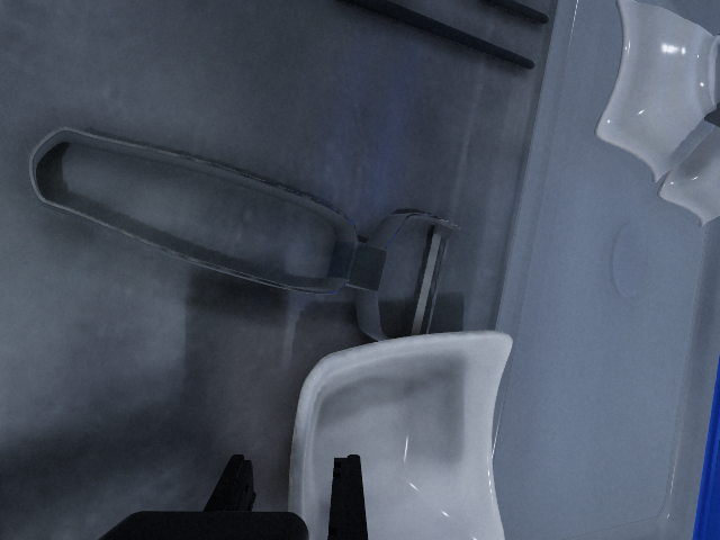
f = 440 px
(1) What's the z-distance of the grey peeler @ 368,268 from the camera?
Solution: Roughly 15.0 cm from the viewpoint.
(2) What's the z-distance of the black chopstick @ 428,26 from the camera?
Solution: Roughly 17.1 cm from the viewpoint.
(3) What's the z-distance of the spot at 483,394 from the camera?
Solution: Roughly 16.1 cm from the viewpoint.
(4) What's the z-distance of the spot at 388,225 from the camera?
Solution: Roughly 16.3 cm from the viewpoint.
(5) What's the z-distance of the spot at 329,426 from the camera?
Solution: Roughly 15.4 cm from the viewpoint.
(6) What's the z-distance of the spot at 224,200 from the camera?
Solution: Roughly 13.5 cm from the viewpoint.
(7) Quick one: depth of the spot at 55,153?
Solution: About 11.1 cm.
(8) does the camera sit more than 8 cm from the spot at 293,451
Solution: Yes
